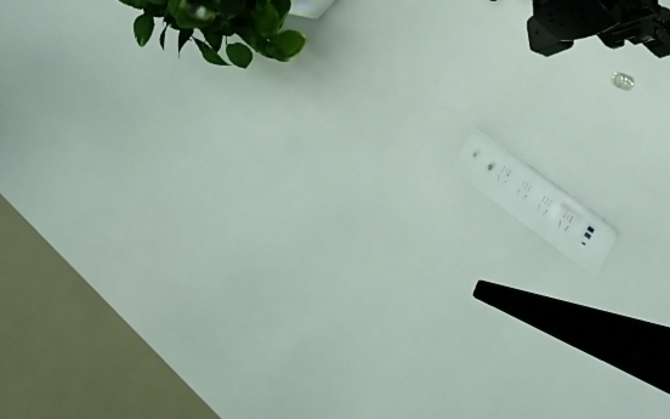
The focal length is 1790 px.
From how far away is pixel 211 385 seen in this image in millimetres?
2832

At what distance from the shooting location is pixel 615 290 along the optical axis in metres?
2.378

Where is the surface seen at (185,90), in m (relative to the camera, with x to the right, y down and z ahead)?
(-0.248, -0.197, 2.978)

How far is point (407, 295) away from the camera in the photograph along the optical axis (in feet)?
8.553

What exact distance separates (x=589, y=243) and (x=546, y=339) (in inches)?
5.68

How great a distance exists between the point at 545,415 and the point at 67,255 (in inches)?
40.50

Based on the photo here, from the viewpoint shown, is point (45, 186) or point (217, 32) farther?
point (45, 186)

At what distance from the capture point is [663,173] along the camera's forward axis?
235.8 cm

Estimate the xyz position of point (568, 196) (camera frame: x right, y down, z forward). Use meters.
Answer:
(0.320, -0.018, 2.447)

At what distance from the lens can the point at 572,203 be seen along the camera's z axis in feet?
8.008

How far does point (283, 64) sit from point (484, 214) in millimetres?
484

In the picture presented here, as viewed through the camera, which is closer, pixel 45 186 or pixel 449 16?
pixel 449 16

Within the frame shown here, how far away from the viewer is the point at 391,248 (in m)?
2.640

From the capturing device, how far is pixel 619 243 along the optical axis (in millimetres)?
2386

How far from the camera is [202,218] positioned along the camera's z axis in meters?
2.905

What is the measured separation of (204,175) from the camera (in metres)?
2.917

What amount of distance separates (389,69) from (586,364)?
0.578m

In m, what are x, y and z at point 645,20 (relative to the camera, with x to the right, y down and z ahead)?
(0.377, -0.230, 2.162)

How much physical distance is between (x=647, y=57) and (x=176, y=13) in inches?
27.26

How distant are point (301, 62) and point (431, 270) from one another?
0.438 meters
